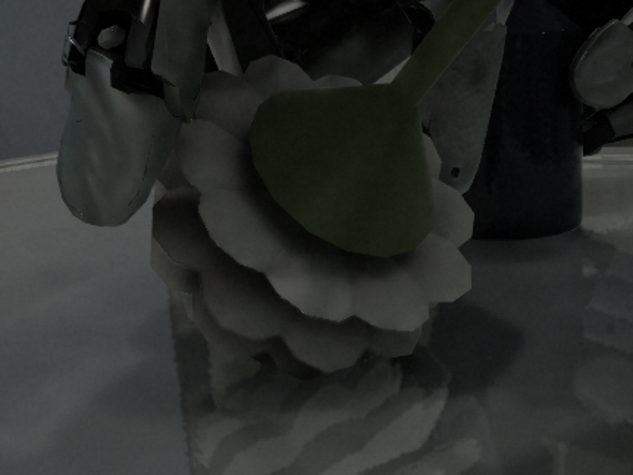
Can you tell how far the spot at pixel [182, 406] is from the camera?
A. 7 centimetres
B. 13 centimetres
B
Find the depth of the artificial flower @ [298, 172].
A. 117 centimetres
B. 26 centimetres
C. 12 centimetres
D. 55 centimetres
C
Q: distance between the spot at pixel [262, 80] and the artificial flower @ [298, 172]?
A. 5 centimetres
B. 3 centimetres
B
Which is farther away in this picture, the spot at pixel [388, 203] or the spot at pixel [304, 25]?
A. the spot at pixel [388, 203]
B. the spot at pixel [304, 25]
B
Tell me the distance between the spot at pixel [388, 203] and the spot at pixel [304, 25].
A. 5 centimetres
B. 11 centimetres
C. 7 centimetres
C
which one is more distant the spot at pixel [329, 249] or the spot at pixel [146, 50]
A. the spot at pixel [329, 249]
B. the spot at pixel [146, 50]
A
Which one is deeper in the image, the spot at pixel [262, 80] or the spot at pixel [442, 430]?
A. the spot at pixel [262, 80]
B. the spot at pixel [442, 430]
A
